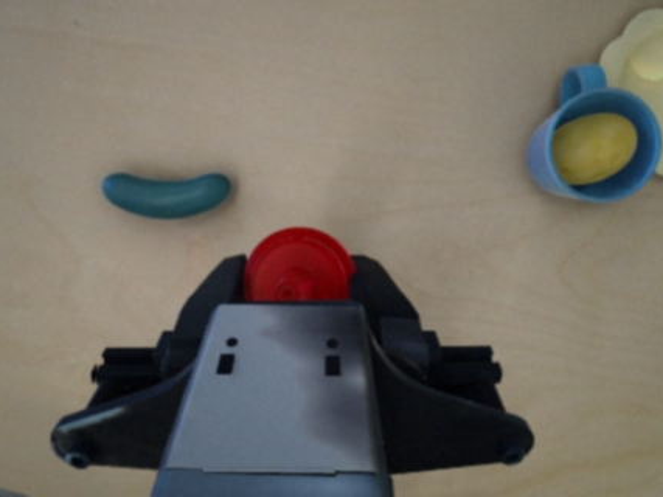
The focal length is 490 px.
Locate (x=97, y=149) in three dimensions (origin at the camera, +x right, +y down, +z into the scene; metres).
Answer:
(-0.138, -0.058, 0.283)

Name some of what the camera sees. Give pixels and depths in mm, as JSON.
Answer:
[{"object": "teal cucumber", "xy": [118, 184], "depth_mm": 261}]

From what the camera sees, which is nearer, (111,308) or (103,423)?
(103,423)

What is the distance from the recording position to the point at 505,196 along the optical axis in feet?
0.95

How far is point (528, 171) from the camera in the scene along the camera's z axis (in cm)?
28.8

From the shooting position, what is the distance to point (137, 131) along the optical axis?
0.928ft

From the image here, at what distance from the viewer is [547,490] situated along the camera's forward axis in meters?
0.30

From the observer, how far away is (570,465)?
299 millimetres

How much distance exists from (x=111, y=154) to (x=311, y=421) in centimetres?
26.5

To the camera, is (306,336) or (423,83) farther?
(423,83)

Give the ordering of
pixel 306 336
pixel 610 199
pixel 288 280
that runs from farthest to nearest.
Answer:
1. pixel 610 199
2. pixel 288 280
3. pixel 306 336

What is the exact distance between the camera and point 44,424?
0.29 meters

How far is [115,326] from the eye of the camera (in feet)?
0.95

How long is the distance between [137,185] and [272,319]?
20.6 cm

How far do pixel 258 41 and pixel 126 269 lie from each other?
15.5 cm

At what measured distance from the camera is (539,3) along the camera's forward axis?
0.28 metres

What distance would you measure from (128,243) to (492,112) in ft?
0.75

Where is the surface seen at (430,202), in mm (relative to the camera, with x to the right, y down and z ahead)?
(59, -27, 288)
